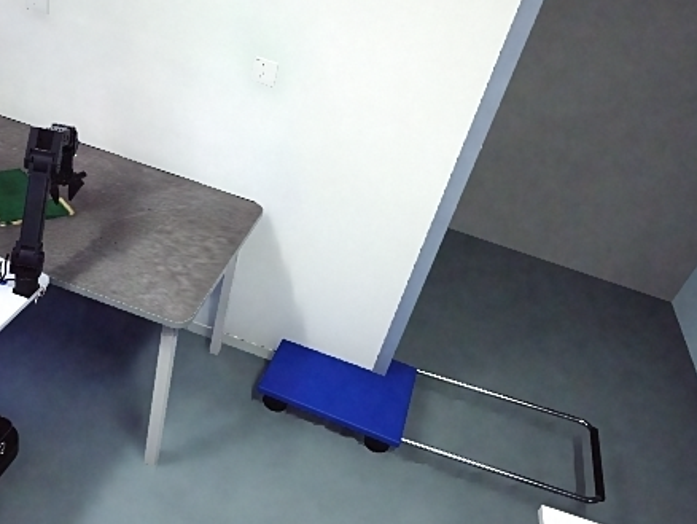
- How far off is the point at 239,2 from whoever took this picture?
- 2.13 m
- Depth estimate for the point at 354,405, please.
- 2.65 m
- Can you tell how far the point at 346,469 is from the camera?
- 2.56 m
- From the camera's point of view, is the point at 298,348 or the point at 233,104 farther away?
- The point at 298,348
